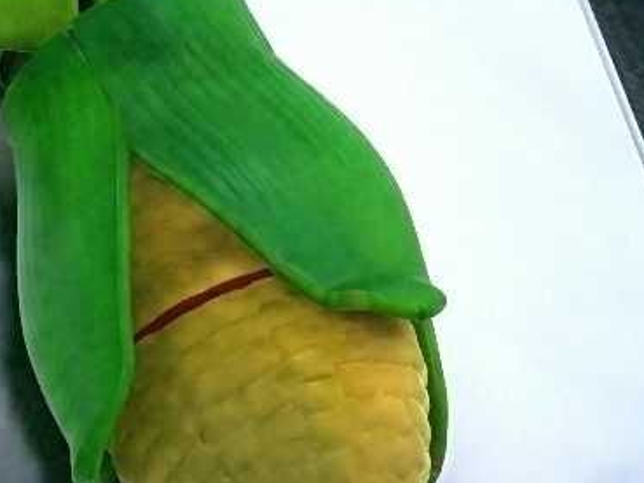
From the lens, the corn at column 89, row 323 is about 18.4 inches away.
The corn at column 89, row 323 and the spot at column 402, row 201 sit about 1.6 inches from each other.
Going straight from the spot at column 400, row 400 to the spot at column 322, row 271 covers 0.7 inches.
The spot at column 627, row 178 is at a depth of 22.9 inches.
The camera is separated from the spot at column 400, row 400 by 18.6 inches.
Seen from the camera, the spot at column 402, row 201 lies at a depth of 19.0 inches.
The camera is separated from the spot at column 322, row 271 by 18.4 inches.
